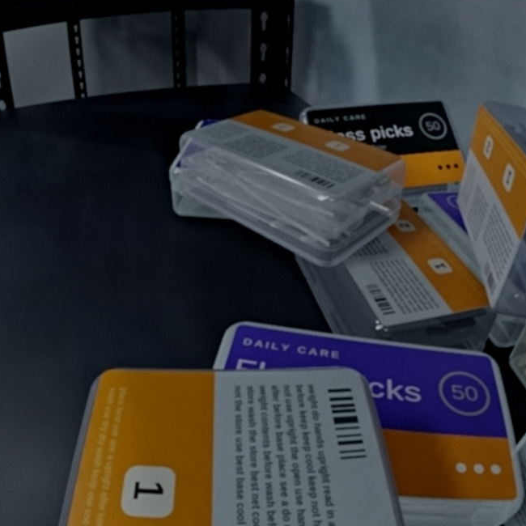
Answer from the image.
* **longest side of the clear floss pick box near (282, 174):** 10 centimeters
* **distance from camera to the clear floss pick box near (282, 174):** 16 centimeters
